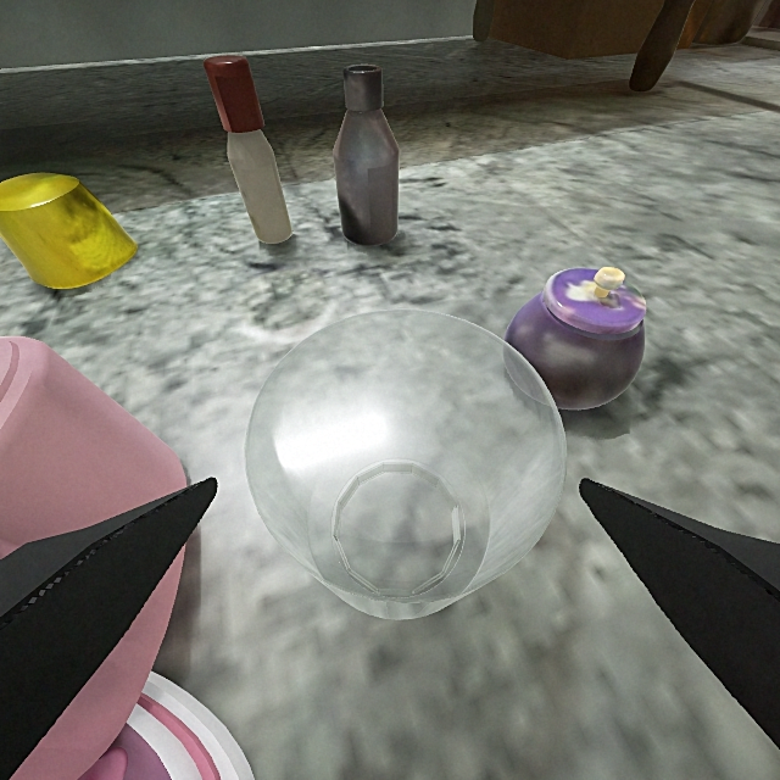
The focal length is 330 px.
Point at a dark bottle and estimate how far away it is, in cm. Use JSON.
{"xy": [362, 194], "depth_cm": 33.1}
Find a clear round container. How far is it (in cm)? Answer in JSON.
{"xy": [373, 441], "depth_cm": 8.5}
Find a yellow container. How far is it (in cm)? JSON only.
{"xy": [65, 249], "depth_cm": 31.7}
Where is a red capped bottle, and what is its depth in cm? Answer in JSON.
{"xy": [276, 222], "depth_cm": 36.3}
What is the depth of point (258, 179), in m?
0.33
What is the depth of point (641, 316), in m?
0.20
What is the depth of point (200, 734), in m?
0.13
